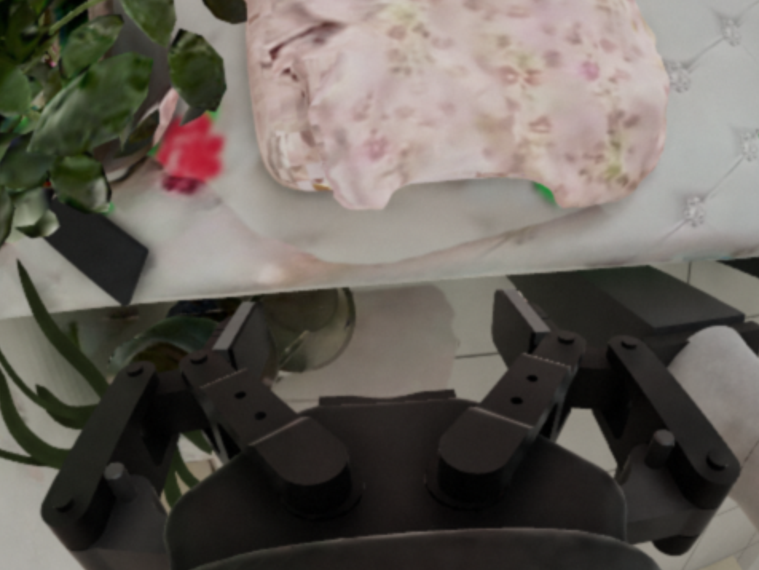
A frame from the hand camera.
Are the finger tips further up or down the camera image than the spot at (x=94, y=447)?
up

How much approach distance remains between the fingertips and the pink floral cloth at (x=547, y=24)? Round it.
14 centimeters

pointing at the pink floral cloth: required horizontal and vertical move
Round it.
right by 12 centimeters / up by 15 centimeters

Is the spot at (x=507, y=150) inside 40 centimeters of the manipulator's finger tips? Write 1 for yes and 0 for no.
1

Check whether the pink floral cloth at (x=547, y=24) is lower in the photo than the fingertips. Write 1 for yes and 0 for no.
0

